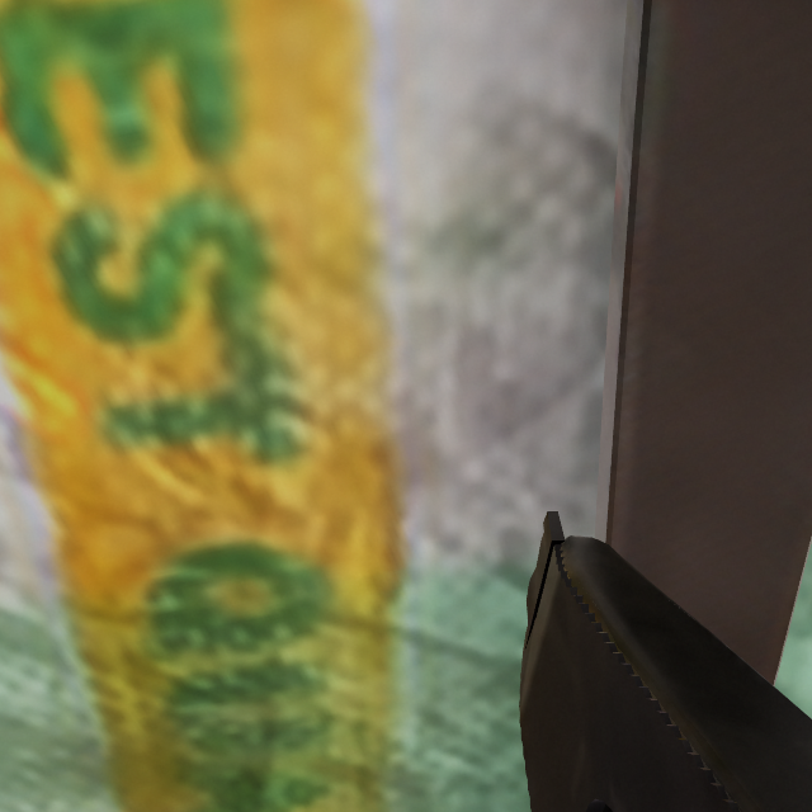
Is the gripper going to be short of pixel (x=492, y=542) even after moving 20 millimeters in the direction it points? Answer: yes
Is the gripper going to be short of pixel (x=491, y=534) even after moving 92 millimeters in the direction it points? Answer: no
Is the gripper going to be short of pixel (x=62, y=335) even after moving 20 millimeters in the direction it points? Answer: yes
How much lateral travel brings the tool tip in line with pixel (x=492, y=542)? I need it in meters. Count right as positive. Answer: 0.036
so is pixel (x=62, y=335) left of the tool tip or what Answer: yes
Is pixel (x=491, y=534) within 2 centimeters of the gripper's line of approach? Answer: no
